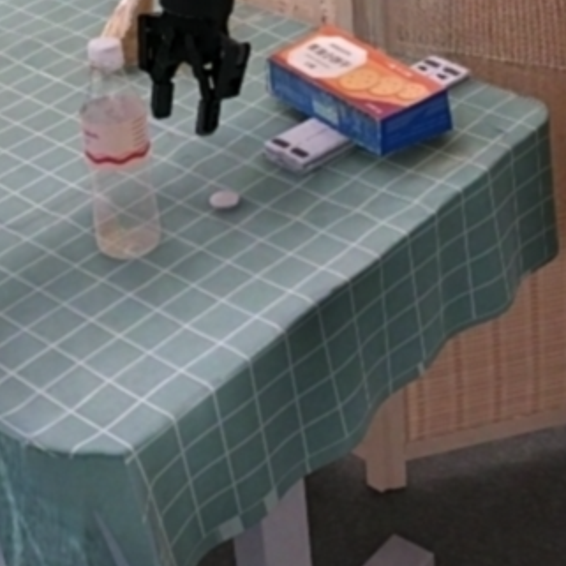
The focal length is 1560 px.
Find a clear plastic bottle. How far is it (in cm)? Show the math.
Position in the image: (108, 115)
Opposite edges: (86, 168), (151, 159)
Size in the image = √((151 − 86)² + (168 − 159)²) = 66 px
True size ≈ 6.2 cm
Depth = focal length × true size / size in the image = 1560 × 6.2 / 66 = 146.5 cm
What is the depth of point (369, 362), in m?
1.546
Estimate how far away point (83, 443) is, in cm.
130.6
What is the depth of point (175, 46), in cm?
157.4
